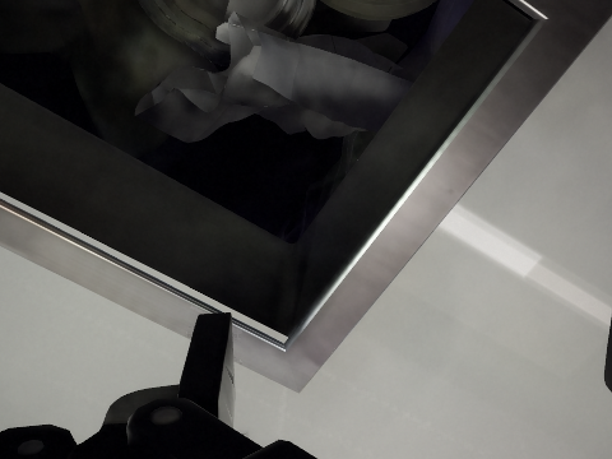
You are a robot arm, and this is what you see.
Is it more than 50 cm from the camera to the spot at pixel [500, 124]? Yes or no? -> no
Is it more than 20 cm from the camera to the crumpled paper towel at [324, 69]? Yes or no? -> yes
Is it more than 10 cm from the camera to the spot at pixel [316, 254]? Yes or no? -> yes
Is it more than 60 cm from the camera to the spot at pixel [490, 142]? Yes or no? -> no
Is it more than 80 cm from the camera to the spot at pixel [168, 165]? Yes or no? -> no
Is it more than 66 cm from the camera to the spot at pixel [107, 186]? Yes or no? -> no
